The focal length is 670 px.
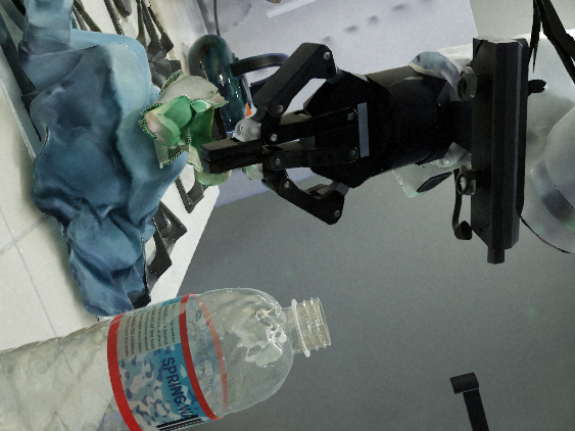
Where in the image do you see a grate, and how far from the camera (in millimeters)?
(163, 46), 1165 millimeters

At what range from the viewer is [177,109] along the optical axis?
0.55m

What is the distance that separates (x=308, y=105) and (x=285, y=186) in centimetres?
5.7

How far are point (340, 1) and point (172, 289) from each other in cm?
135.9

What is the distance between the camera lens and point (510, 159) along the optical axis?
1.383 feet

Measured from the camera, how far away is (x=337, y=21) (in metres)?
1.94

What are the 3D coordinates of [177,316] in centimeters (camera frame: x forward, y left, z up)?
(32.0, 5.3, -4.8)

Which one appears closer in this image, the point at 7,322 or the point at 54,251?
the point at 7,322

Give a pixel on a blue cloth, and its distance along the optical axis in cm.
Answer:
[81, 184], 51.7 cm

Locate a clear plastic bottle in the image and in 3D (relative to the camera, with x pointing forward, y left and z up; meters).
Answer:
[192, 358], at (0.309, 0.044, -0.066)

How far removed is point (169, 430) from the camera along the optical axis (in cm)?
32.7

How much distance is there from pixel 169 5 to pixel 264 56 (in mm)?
226

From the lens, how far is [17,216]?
1.542 feet

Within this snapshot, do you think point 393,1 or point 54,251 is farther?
point 393,1

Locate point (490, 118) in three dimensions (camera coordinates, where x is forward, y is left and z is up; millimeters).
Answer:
(421, -126, 60)

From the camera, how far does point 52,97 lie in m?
0.51

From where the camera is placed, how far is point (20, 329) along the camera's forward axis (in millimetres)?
430

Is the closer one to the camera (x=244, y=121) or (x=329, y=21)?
(x=244, y=121)

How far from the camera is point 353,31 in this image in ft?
6.40

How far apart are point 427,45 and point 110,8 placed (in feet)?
4.07
